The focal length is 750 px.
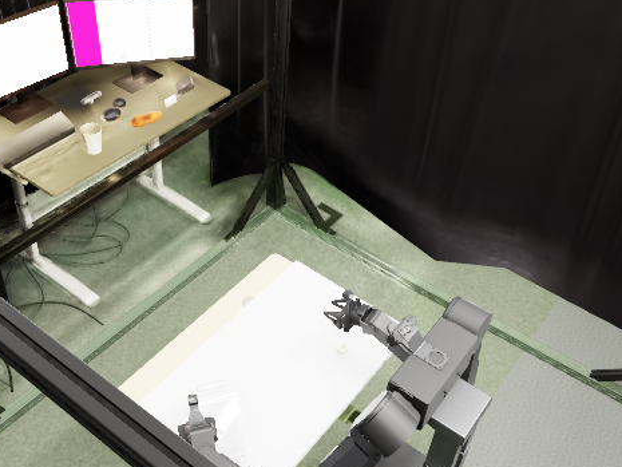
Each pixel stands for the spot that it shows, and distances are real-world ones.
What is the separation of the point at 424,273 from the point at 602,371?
93.0 cm

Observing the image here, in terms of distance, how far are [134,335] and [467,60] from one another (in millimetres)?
1856

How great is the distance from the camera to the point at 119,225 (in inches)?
149.91

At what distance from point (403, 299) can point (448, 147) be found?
0.75 m

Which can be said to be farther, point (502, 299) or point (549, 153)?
point (502, 299)

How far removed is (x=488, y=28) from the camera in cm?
298.1

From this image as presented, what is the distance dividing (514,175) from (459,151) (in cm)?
27.7

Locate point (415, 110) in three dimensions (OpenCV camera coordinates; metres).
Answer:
(0.482, -0.569, 3.443)

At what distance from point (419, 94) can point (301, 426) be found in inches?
67.21

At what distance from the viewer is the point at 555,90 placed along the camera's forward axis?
3.07 metres

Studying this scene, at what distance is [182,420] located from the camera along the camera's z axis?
228.6 cm

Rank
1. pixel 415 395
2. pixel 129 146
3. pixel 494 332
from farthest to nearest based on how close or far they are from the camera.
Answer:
pixel 494 332
pixel 129 146
pixel 415 395

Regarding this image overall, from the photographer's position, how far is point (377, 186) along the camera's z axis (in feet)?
12.69

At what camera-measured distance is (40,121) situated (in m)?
3.18

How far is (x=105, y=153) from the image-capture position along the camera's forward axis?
305.9cm

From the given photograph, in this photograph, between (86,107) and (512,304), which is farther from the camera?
(512,304)

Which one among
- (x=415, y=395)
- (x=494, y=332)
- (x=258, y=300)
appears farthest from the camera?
(x=494, y=332)

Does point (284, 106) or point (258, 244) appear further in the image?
point (258, 244)

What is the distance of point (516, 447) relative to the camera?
9.986ft

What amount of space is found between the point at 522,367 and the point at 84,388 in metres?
2.70

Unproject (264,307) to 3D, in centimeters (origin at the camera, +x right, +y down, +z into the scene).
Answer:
(-16.2, 25.5, 262.5)

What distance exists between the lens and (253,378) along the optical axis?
2.41 metres

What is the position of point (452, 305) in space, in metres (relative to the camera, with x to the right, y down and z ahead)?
(0.382, 0.194, 2.020)
